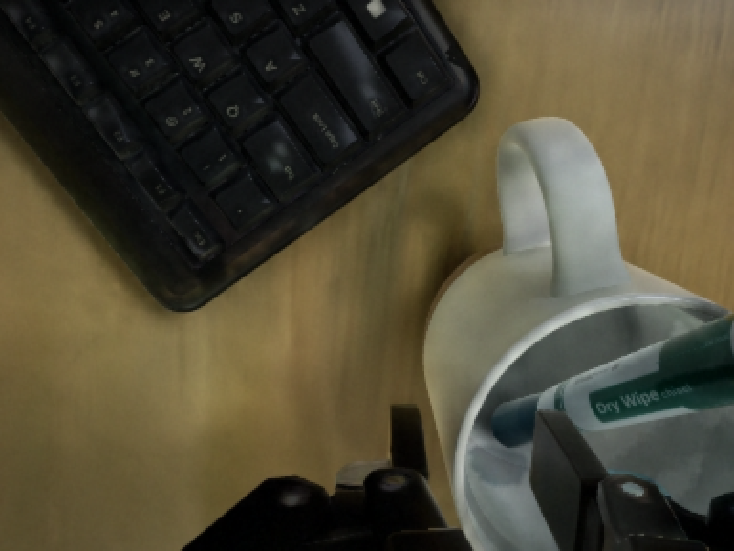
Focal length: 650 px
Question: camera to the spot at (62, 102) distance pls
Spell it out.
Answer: Twenty-two centimetres.

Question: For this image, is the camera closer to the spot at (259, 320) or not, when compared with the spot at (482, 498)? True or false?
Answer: False.

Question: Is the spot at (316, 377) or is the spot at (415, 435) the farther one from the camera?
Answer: The spot at (316, 377).

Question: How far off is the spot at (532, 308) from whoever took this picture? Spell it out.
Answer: Sixteen centimetres.

